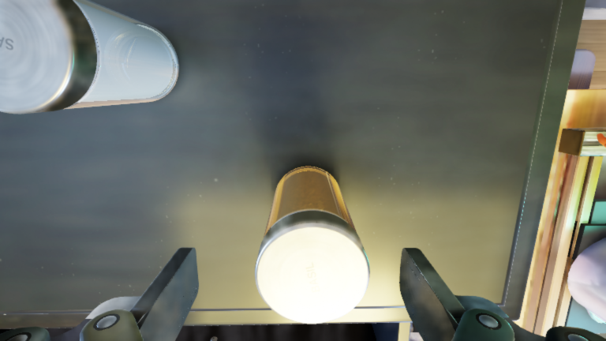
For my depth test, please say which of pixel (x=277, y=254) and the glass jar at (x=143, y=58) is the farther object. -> The glass jar at (x=143, y=58).
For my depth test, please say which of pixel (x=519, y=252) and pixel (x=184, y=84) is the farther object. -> Pixel (x=519, y=252).
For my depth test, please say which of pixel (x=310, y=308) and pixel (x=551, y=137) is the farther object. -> Pixel (x=551, y=137).
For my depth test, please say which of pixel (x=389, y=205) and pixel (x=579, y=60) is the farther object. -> Pixel (x=579, y=60).
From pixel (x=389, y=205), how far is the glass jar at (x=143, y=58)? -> 166 mm.
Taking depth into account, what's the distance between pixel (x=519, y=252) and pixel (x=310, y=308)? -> 186 mm.
